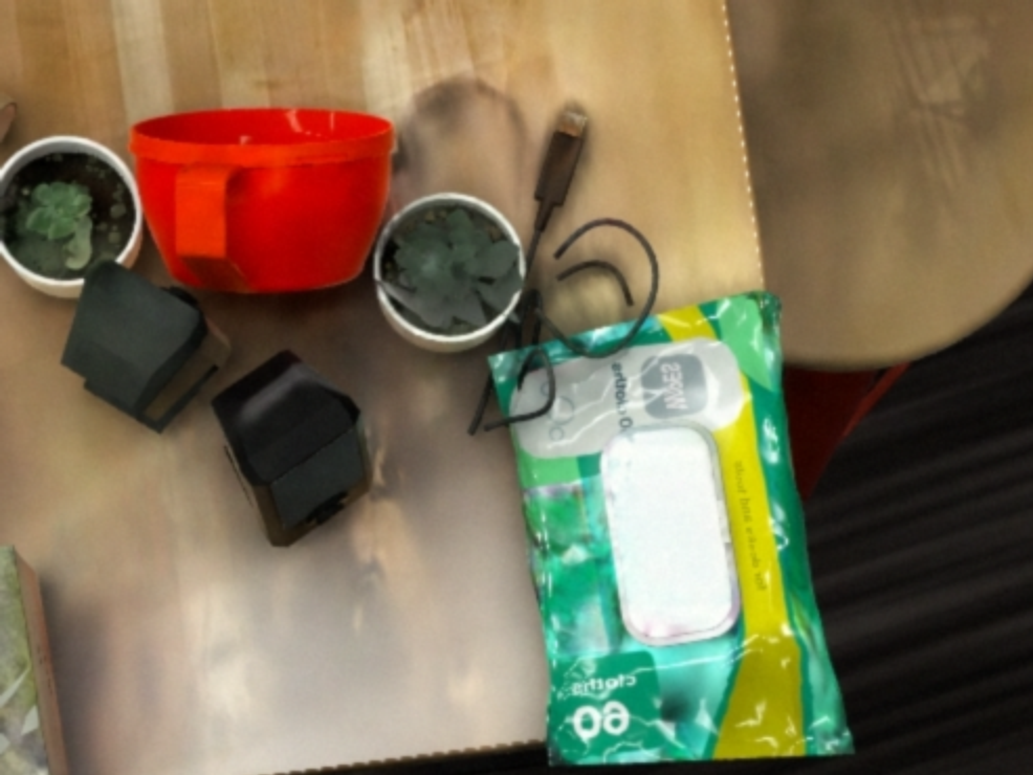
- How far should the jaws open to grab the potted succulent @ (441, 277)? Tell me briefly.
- roughly 0.08 meters
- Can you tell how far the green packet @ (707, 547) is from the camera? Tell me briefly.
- About 1.90 meters.
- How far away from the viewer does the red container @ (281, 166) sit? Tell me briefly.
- Around 1.81 meters.
